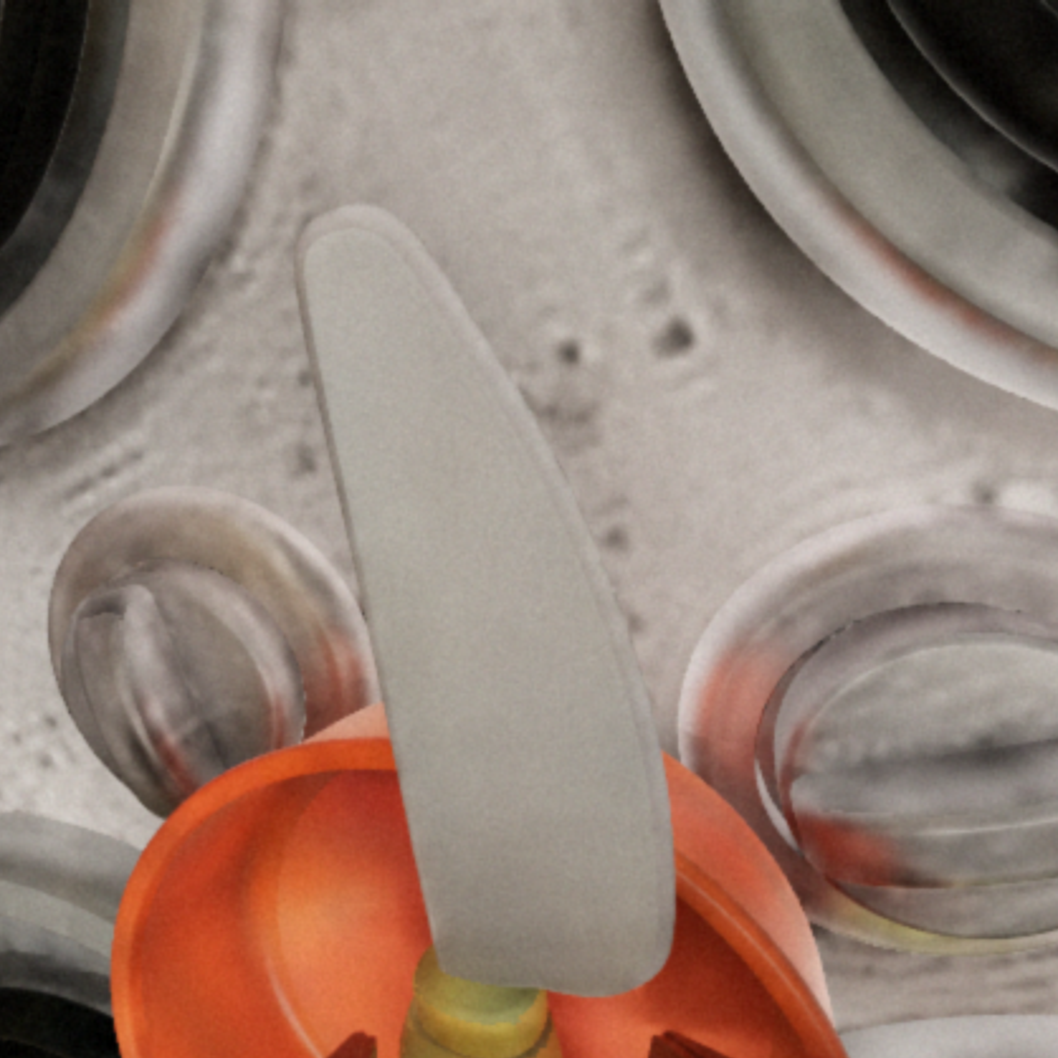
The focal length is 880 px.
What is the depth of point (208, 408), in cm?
11.7
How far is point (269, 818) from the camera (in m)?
0.125
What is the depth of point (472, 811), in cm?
8.1
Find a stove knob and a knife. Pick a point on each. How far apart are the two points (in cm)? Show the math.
Stove knob: at (978, 828), depth ≈ 8.0 cm
Knife: at (520, 907), depth ≈ 8.5 cm
Gap in the image plane ≈ 4.2 cm
Depth gap = 8.5 - 8.0 = 0.5 cm
Total distance = √(gap in the image plane² + depth gap²) = √(4.2² + 0.5²) = 4.2 cm
